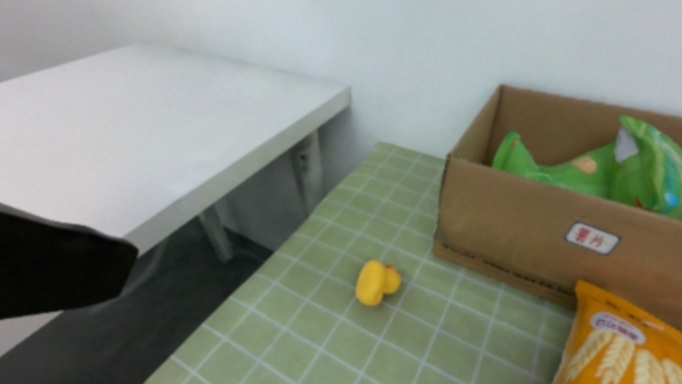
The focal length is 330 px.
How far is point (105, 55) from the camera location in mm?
802

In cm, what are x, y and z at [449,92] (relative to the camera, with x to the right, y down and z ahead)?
(17.0, -14.9, 50.6)

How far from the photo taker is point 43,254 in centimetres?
10.8

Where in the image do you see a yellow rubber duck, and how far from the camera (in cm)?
[386,283], 35.8 cm

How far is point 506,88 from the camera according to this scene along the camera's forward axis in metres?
0.441

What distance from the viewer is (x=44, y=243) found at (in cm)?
10.8

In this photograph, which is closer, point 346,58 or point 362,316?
point 362,316

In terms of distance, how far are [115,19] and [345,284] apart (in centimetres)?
94.6

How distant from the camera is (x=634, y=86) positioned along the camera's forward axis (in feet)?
1.218

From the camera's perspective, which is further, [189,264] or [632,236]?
[189,264]

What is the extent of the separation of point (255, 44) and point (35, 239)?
65.5 cm

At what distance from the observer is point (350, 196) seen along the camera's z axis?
51.3 cm

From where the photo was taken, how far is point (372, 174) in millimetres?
554

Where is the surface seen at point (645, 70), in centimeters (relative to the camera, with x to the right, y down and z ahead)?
(34.6, -13.6, 35.9)

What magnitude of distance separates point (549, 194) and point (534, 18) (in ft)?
0.804

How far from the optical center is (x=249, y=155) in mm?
453

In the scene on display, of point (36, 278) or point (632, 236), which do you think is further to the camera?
point (632, 236)

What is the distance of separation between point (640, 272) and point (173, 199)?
46.3 centimetres
